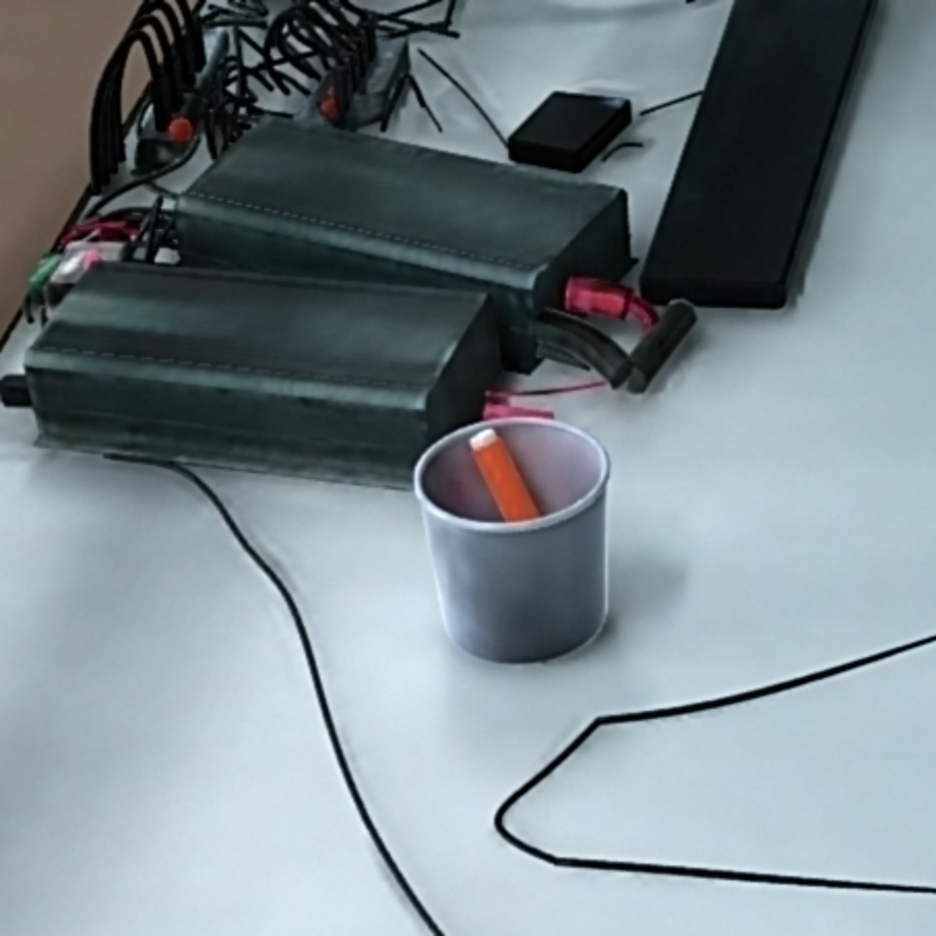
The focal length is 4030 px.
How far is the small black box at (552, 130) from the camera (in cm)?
245.8
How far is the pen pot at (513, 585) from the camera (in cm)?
210.5
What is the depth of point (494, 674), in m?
2.05
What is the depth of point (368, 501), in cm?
219.3
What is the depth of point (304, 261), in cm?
233.2
